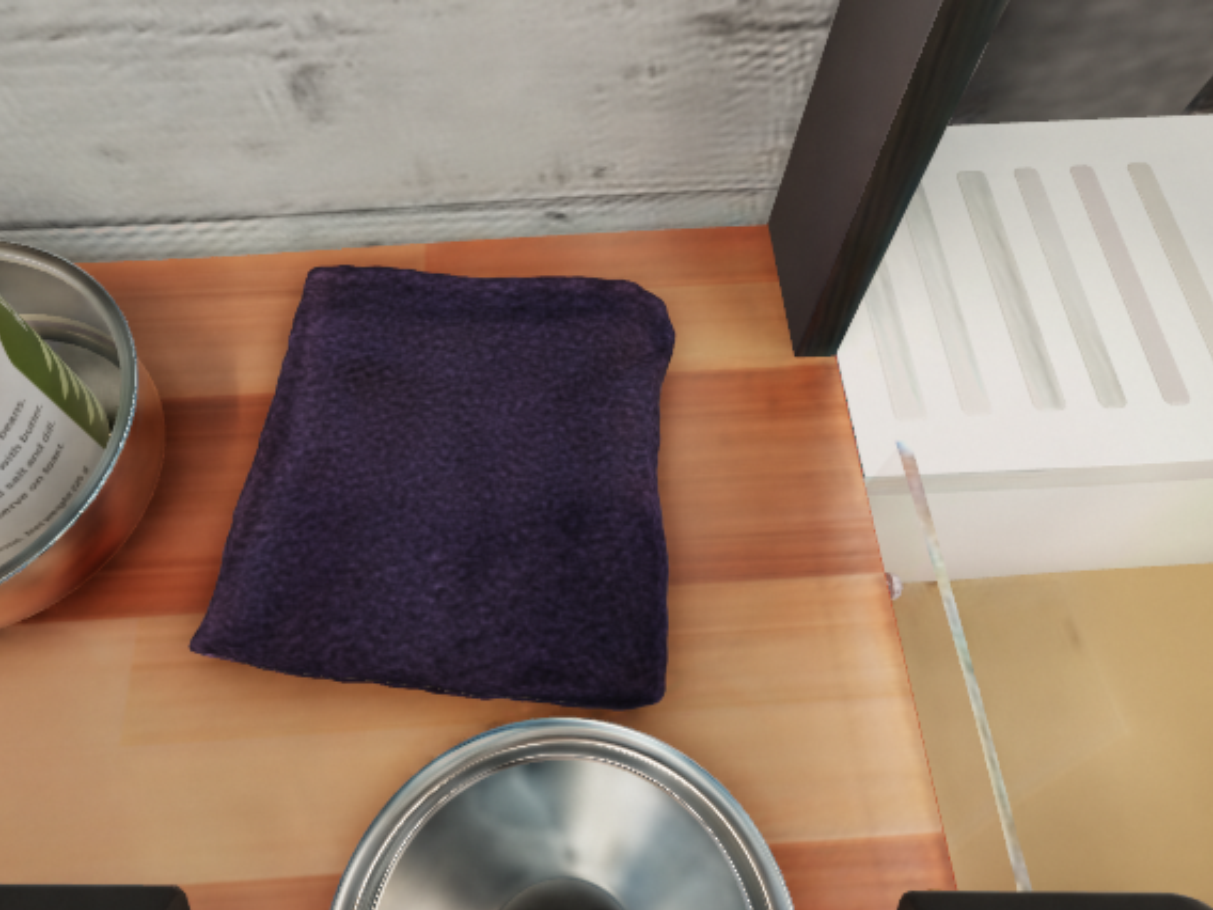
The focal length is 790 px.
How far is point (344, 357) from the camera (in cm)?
20.3
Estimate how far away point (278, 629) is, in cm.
17.7
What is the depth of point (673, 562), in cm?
19.2
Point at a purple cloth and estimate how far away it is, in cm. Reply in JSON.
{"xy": [496, 558], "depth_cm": 18.2}
